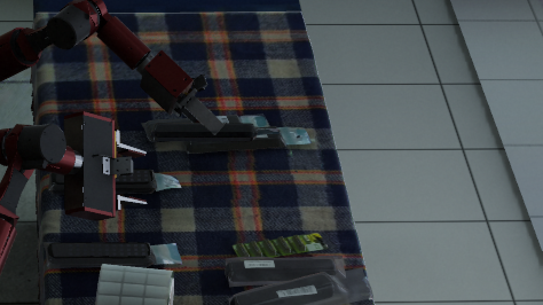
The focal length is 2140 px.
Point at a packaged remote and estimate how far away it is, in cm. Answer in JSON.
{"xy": [186, 135], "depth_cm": 359.3}
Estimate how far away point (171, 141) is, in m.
3.75
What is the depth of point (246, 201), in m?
3.60
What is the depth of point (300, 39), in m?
4.06
